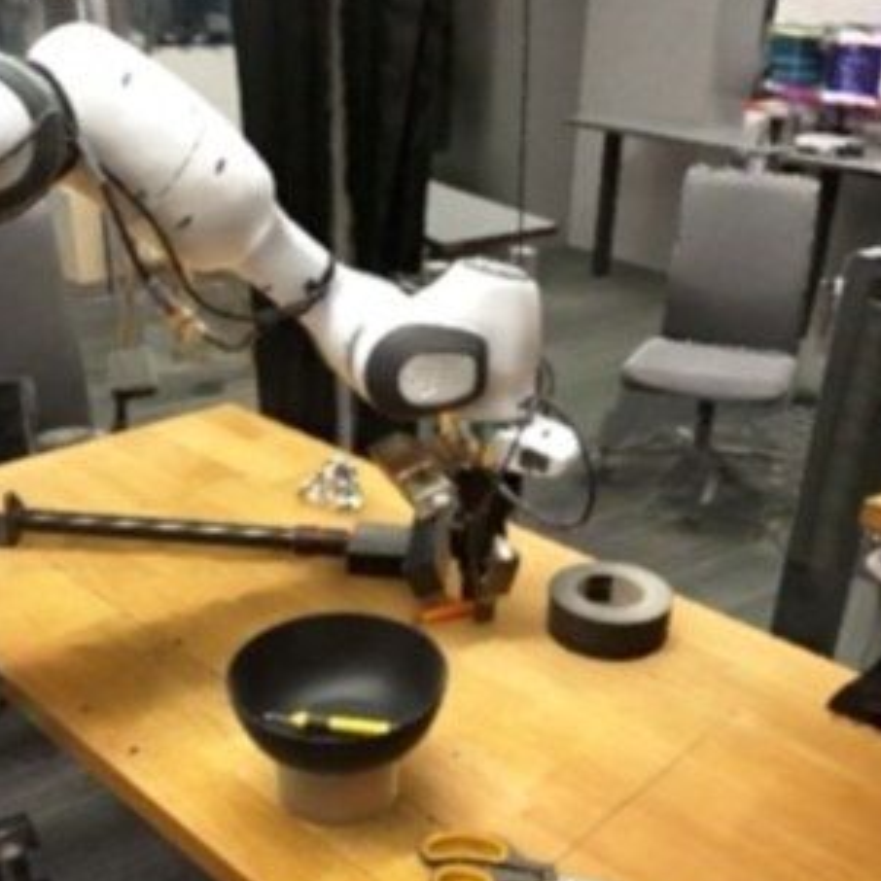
The breadth of the dark grey tape roll is about 122 millimetres.
Of the pair the dark grey tape roll and the black bowl, the one farther out is the dark grey tape roll.
